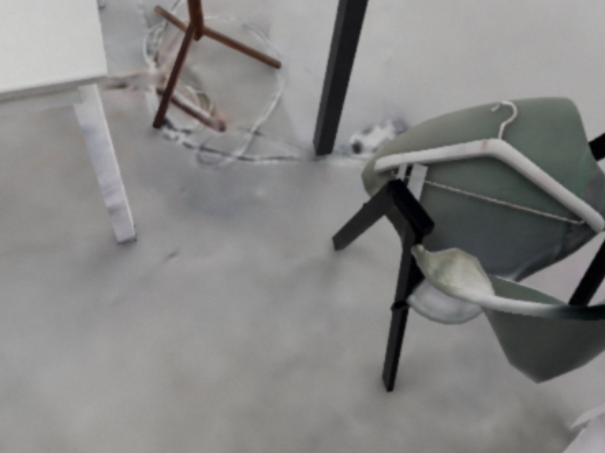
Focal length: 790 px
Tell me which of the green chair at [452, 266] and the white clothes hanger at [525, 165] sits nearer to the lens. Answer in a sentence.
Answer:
Comparing the green chair at [452, 266] with the white clothes hanger at [525, 165], the nearer to the camera is the green chair.
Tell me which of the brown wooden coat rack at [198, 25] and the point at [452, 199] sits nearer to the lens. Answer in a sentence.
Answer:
Comparing the brown wooden coat rack at [198, 25] with the point at [452, 199], the nearer to the camera is the point at [452, 199].
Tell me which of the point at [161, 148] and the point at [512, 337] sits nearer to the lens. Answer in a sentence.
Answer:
Comparing the point at [161, 148] with the point at [512, 337], the nearer to the camera is the point at [512, 337].
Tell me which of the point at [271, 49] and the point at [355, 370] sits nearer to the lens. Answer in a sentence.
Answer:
Comparing the point at [271, 49] with the point at [355, 370], the nearer to the camera is the point at [355, 370].
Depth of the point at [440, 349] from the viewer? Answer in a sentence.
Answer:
From the look of it, the point at [440, 349] is 190 cm from the camera.
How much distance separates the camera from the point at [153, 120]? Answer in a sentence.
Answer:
The estimated depth of the point at [153, 120] from the camera is 207 cm.
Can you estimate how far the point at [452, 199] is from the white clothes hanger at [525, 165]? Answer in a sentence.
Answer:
The point at [452, 199] lies at a distance from the white clothes hanger at [525, 165] of about 15 cm.
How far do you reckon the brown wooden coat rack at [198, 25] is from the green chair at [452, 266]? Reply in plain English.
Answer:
Straight-line distance, the brown wooden coat rack at [198, 25] to the green chair at [452, 266]: 100 cm.
